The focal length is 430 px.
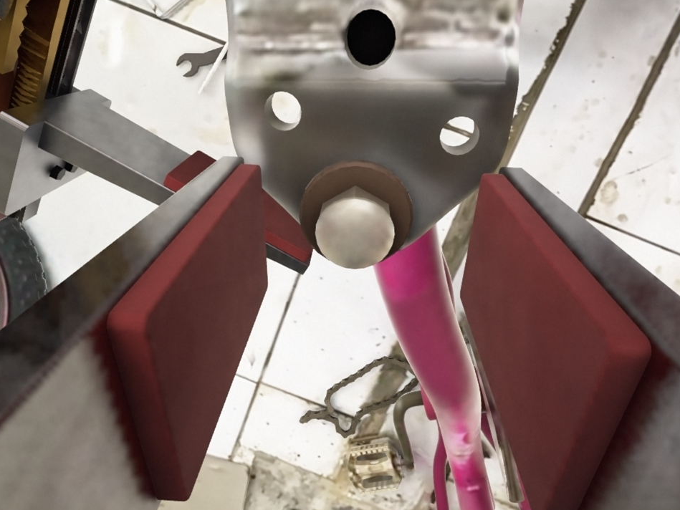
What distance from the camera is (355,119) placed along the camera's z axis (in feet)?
0.247

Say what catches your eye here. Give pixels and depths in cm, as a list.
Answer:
- silver hex key (156, 10): 50.7 cm
- dark spanner (198, 61): 51.5 cm

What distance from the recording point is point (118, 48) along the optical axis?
526 mm

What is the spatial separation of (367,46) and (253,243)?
0.143ft

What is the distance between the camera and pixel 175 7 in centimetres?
50.5

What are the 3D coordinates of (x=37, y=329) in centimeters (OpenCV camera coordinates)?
(-2.1, 0.5, 3.0)

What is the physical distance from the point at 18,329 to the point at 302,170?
57 mm

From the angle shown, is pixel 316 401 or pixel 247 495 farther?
pixel 247 495

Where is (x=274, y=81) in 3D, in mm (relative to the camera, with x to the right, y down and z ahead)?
(-11, -30, 74)

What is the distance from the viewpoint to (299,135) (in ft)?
0.255

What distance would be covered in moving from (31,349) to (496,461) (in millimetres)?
674

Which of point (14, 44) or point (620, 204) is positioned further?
point (620, 204)

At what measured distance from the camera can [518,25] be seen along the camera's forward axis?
7.3cm

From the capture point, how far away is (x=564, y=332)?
1.53 inches

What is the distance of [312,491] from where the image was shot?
0.632 m

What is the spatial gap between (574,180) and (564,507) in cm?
54.5

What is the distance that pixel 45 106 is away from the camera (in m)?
0.106

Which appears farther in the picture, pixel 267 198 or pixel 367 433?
pixel 367 433
